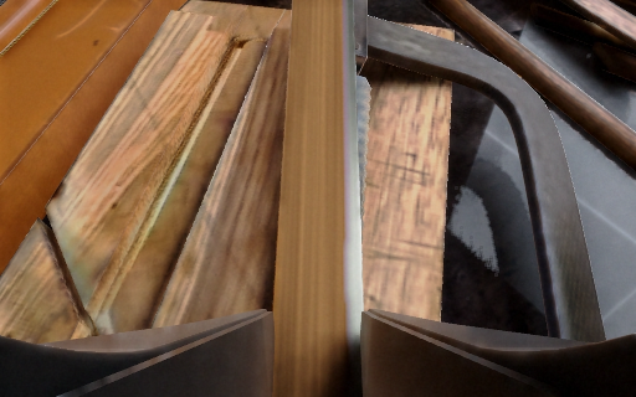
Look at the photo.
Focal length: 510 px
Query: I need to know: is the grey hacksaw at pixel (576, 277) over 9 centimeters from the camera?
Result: yes
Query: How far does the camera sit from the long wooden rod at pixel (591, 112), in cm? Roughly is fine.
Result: around 26 centimeters
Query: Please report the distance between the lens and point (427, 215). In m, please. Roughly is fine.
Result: around 0.19 meters
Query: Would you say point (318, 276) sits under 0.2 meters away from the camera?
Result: yes
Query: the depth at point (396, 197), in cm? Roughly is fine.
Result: around 20 centimeters
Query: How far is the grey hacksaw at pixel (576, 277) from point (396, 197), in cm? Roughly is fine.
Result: around 7 centimeters
